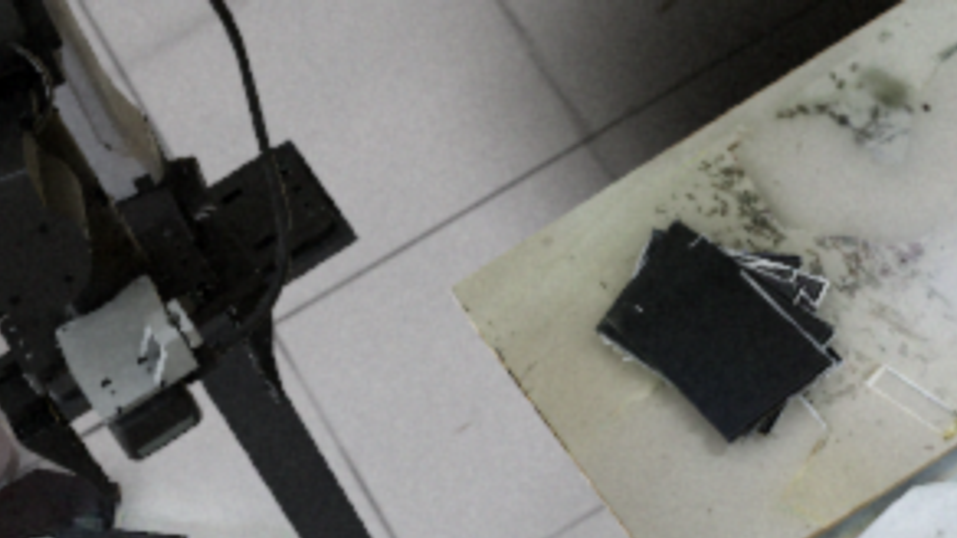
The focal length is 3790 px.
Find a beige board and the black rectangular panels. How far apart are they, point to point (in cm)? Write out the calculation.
Beige board: pixel (768, 168), depth: about 225.1 cm
Black rectangular panels: pixel (725, 323), depth: about 219.8 cm
Gap in the image plane: about 9.8 cm
Depth gap = 225.1 - 219.8 = 5.3 cm
Distance = sqrt(gap in the image plane^2 + depth gap^2) = sqrt(9.8^2 + 5.3^2) = 11.1 cm
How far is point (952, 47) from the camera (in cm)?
226.5
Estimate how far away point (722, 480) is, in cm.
216.9
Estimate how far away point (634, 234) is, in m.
2.248
